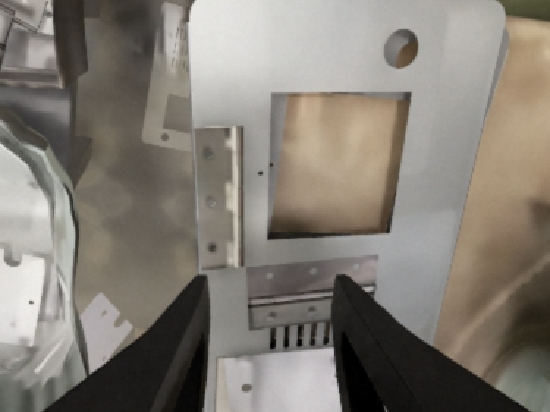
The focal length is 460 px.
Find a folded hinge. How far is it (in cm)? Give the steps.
Location: (226, 166)
Edge pixels: (218, 126), (220, 268)
Size in pixels = √((220 - 218)² + (268 - 126)²) = 142 px
Physical size ≈ 7.0 cm
Depth = focal length × physical size / size in pixels = 460 × 7.0 / 142 = 22.7 cm
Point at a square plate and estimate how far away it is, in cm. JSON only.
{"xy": [298, 386], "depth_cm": 27.6}
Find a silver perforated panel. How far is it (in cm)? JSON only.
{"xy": [351, 37], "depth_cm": 19.8}
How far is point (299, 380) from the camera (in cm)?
27.4
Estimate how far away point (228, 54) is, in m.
0.193
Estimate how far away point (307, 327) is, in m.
0.262
